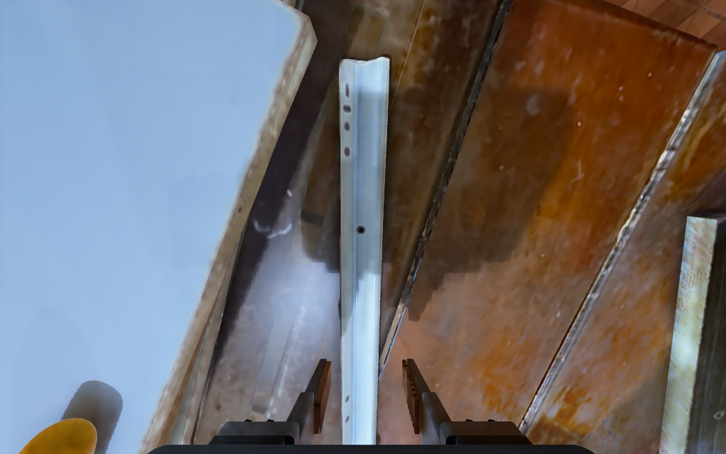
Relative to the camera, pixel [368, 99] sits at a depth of 0.146 m.
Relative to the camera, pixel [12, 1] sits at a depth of 0.073 m.
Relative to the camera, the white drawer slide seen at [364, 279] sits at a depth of 0.171 m.
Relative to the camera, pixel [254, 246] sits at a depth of 0.172 m.
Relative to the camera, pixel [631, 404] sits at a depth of 0.199 m.
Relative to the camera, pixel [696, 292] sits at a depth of 0.168 m.
